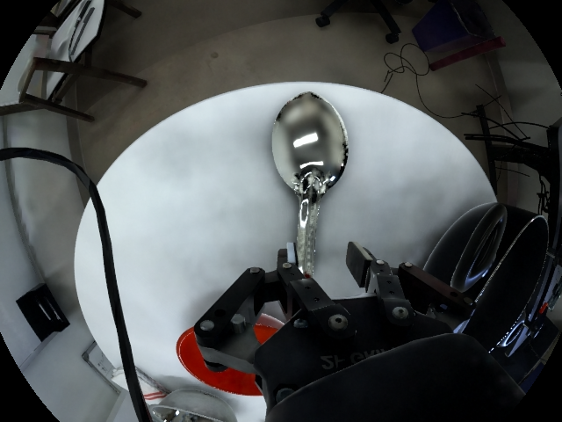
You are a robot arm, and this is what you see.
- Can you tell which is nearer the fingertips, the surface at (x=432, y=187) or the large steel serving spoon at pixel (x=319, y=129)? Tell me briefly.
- Looks like the large steel serving spoon at pixel (x=319, y=129).
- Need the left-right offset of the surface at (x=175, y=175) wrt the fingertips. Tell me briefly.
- Just about 140 mm to the left.
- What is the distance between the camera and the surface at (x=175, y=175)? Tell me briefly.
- 193 mm, roughly.
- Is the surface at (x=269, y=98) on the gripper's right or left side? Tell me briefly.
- Left, I think.
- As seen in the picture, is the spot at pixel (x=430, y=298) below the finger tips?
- Yes.
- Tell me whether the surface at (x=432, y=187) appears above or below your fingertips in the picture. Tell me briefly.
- The surface at (x=432, y=187) appears above the fingertips in the picture.
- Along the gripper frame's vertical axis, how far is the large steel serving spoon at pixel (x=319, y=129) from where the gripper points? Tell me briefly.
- It's 99 mm up.
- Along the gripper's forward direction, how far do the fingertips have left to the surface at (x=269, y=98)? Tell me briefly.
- 43 mm or so.
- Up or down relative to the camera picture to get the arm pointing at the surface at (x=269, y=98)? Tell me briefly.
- Up in the wrist-cam view.
